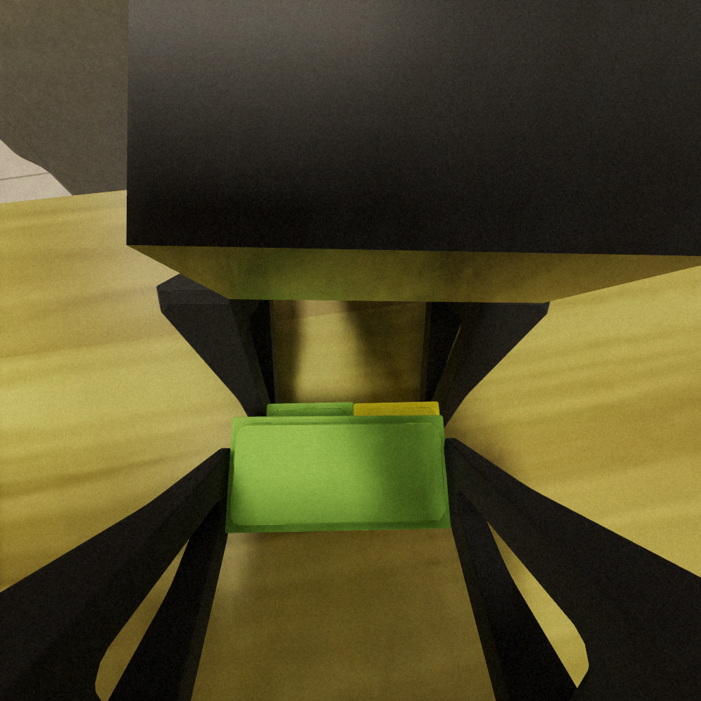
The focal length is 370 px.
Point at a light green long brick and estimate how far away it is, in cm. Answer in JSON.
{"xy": [270, 459], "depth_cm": 10.2}
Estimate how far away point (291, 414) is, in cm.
12.9
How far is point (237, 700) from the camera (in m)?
0.14
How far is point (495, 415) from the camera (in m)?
0.17
